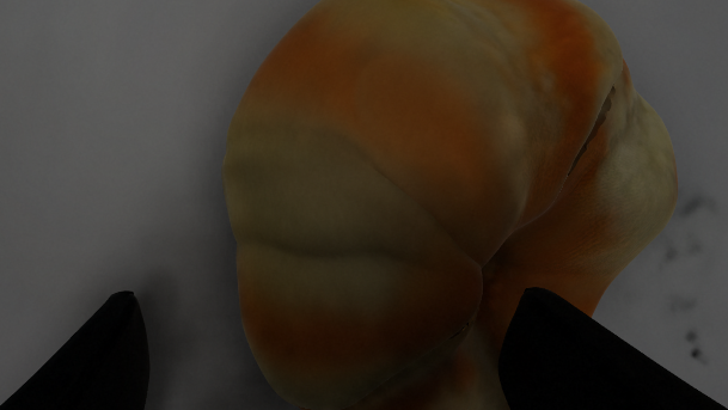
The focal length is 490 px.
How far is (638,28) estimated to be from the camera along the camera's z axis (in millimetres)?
148

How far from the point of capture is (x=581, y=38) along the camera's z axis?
0.311ft

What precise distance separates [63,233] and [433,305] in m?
0.082

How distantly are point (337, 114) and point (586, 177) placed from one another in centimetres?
5.8

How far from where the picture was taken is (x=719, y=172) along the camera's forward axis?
0.531 feet

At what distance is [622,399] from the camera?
0.245 ft

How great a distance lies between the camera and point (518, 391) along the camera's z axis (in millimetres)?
99

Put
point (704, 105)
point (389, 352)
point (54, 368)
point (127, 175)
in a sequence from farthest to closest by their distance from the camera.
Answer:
point (704, 105)
point (127, 175)
point (389, 352)
point (54, 368)

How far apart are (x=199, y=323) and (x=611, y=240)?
9.6cm

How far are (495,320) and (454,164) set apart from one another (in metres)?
0.061

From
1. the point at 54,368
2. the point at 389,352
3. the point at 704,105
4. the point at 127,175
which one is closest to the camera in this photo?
the point at 54,368

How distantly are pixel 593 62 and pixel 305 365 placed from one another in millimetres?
75

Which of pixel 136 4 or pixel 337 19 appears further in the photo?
pixel 136 4

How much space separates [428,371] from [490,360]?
3.3 centimetres

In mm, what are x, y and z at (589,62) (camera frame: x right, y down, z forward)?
(39, -26, 95)

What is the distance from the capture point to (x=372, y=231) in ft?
0.261

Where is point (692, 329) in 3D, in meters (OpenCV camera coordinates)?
(0.094, 0.036, 0.165)

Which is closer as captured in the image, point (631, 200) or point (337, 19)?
point (337, 19)

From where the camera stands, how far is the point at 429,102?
0.077 m

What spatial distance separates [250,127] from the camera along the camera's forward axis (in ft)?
0.282

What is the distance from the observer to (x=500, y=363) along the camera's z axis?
4.19 inches

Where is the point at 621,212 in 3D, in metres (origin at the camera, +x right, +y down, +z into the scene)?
(0.052, 0.001, 0.114)

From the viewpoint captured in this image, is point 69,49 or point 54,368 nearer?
point 54,368
